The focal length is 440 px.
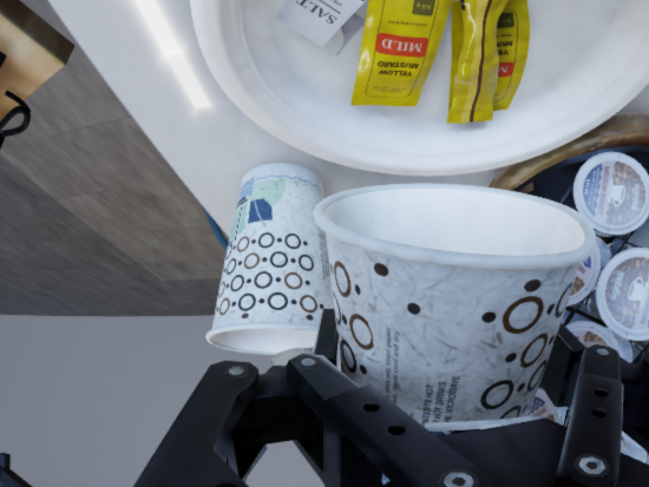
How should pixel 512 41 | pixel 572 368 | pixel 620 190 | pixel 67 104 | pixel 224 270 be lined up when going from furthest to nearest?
pixel 67 104, pixel 224 270, pixel 620 190, pixel 512 41, pixel 572 368

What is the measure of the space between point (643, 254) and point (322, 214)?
187 millimetres

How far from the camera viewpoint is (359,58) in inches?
7.97

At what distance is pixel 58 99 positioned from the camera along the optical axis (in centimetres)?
134.9

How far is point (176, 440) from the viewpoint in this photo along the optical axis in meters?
0.080

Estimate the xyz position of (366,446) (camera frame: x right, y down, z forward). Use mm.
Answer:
(8, 39, 79)

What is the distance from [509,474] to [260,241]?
0.206 meters

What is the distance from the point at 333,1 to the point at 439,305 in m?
0.137

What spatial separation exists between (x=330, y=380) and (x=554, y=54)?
0.194m

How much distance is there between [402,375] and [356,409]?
2.8 centimetres

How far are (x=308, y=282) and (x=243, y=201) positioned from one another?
7.4 cm

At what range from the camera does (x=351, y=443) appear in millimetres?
90

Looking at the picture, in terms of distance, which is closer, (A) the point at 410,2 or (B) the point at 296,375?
(B) the point at 296,375

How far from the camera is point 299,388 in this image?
10.5 centimetres

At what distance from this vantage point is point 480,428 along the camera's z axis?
89mm

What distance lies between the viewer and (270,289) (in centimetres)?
24.2

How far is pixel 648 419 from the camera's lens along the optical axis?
9.9cm

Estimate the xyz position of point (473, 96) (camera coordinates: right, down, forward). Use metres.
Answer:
(0.077, -0.076, 0.211)

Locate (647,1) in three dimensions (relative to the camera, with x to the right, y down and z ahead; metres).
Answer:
(0.143, -0.108, 0.139)

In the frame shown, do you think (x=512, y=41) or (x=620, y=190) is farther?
(x=620, y=190)

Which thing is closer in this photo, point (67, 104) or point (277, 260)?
point (277, 260)

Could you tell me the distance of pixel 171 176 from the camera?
1.859 metres

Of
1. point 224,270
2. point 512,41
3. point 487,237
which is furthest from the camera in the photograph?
point 224,270
